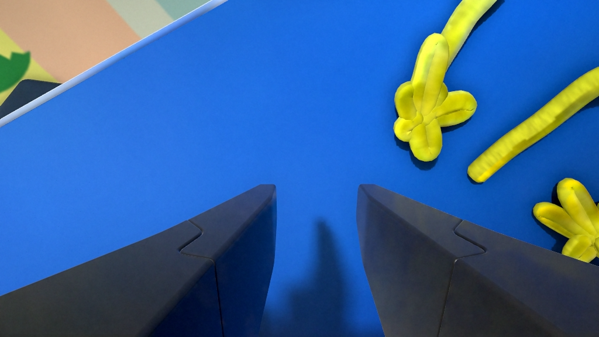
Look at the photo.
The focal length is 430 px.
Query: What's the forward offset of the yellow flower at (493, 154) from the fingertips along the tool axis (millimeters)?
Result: 50 millimeters.
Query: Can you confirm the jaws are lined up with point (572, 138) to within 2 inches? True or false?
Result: False.
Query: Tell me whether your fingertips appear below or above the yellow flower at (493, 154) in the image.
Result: Below.
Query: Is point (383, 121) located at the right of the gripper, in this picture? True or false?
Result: True.
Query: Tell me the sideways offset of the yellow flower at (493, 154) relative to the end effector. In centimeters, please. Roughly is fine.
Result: 7 centimeters to the right.
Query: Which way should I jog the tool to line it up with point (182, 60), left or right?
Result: Left.
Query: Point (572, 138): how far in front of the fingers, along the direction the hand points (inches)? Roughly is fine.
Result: 2 inches.
